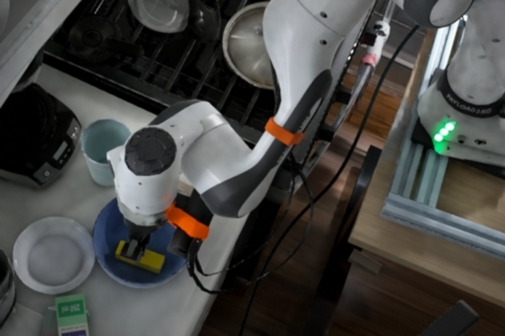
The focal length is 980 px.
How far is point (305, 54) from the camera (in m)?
1.30
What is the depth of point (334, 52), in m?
1.33
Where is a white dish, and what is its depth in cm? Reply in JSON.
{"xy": [66, 250], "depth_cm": 168.5}
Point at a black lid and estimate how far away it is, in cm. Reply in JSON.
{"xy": [98, 34], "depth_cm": 183.7}
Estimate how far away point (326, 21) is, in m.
1.29
